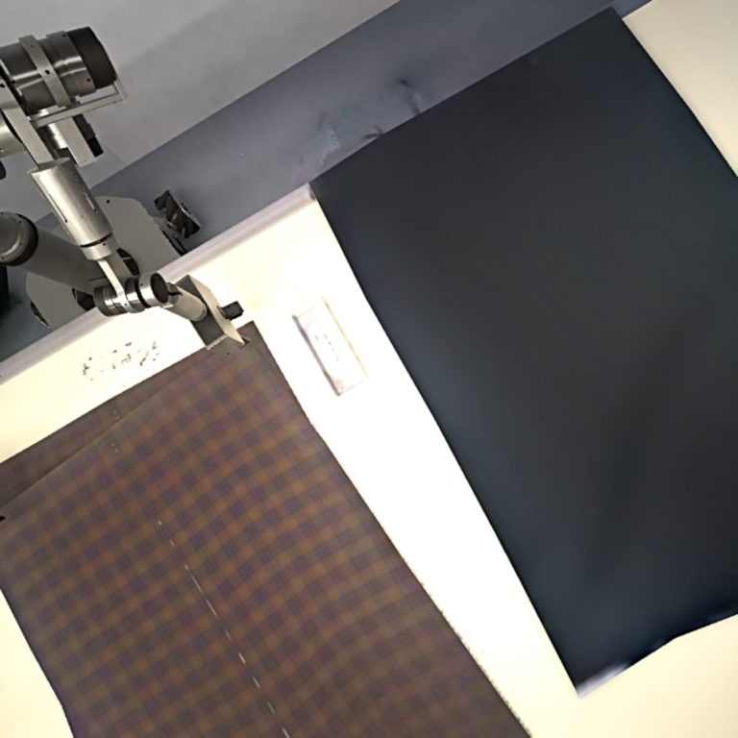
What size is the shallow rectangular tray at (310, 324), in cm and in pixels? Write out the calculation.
Actual size ≈ 22.6 cm
Opposite edges: (304, 304), (353, 390)
Size in pixels = √((353 − 304)² + (390 − 304)²) = 99 px
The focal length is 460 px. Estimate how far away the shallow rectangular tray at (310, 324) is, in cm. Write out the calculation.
Distance = focal length × actual size / size in pixels = 460 × 22.6 / 99 = 105.0 cm
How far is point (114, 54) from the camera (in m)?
1.56
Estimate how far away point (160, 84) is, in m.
1.74
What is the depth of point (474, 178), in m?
1.04
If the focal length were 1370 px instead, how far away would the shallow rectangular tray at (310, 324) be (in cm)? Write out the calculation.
Distance = focal length × actual size / size in pixels = 1370 × 22.6 / 99 = 312.7 cm
